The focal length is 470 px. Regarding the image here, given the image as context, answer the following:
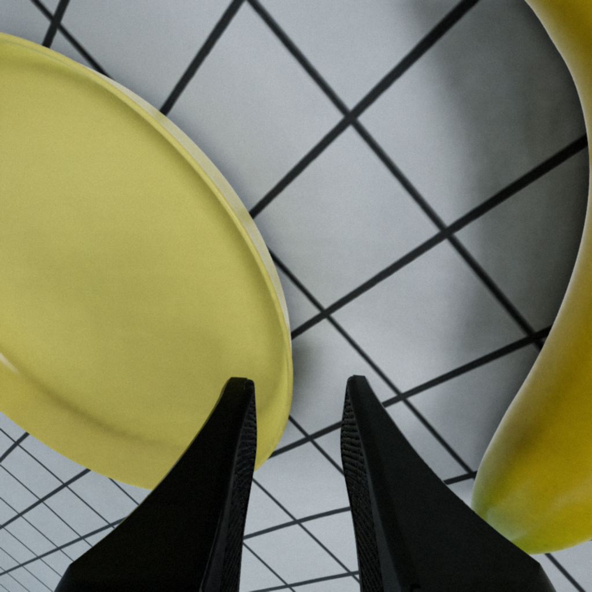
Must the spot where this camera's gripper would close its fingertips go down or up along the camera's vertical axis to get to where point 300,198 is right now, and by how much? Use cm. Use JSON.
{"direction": "up", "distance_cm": 5.7}

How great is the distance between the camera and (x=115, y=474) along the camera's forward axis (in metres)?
0.220

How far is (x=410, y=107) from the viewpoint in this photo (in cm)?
11.5

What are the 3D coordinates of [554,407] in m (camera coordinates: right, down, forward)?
(0.058, 0.025, 0.106)

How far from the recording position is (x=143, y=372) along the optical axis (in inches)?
7.95

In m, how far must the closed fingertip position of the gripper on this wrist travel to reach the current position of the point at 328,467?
0.074

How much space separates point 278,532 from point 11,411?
14.4 cm

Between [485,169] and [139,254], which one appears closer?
[485,169]

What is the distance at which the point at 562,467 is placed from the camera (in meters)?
0.109

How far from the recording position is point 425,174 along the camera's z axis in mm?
121

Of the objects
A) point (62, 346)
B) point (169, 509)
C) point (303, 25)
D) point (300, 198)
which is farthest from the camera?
point (62, 346)

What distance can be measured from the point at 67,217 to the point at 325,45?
111 millimetres

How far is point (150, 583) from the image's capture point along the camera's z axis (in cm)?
6.5

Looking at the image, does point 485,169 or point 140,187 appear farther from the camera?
point 140,187

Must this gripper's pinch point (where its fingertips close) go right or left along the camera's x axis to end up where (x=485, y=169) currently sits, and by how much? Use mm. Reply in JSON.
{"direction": "right", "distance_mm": 46}

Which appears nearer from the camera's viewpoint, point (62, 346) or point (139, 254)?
point (139, 254)

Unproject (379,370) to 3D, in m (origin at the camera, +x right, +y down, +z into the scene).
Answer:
(0.028, 0.025, 0.159)

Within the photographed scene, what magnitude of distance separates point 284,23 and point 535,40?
2.25 inches

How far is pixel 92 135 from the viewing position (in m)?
0.149

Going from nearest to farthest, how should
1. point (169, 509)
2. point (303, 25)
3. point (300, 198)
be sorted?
point (169, 509)
point (303, 25)
point (300, 198)

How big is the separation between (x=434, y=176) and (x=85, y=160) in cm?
11.1

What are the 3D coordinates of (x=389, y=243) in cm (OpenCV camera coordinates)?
(2.7, -1.5, 13.5)

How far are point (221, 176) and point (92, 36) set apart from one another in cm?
5.6

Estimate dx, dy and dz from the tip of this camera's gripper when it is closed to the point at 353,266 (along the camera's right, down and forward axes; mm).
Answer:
(17, -37, 8)

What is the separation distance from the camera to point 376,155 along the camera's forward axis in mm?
123

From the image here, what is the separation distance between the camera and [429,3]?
4.05 inches

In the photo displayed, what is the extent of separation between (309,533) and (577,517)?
0.142 metres
